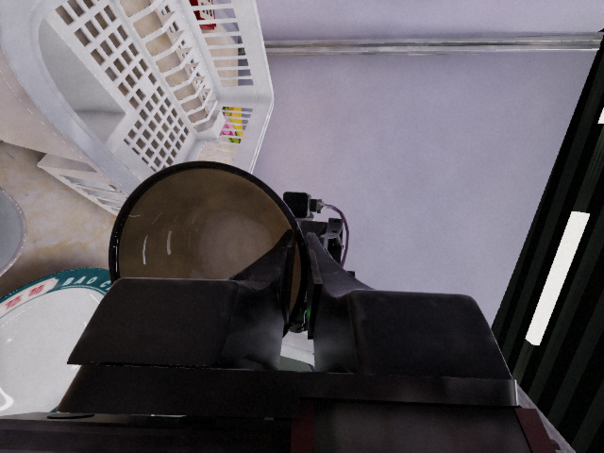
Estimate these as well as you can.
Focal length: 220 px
- The white dish rack @ column 66, row 79 — depth in m?
= 0.20
- Of pixel column 186, row 204 and pixel column 495, row 109, which is a longer way from the camera?
= pixel column 495, row 109
- Between the white dish rack @ column 66, row 79 and pixel column 370, row 67, what's the distance in m?
= 0.70
